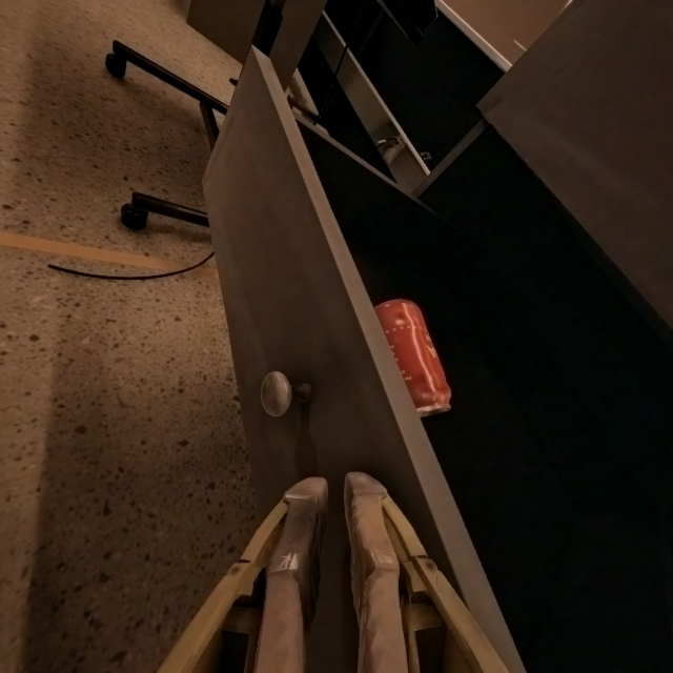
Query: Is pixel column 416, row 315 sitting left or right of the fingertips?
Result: right
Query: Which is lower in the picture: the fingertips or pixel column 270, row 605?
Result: pixel column 270, row 605
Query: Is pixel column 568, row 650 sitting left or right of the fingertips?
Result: right
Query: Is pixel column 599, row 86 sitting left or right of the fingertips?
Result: right
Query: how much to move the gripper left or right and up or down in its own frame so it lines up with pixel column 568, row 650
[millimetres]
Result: right by 197, down by 216
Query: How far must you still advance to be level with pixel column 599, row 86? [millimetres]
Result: 222
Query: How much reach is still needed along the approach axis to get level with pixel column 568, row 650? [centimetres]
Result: 5.9
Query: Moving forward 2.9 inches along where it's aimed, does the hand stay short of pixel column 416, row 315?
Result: yes
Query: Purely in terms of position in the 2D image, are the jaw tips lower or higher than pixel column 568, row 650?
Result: higher
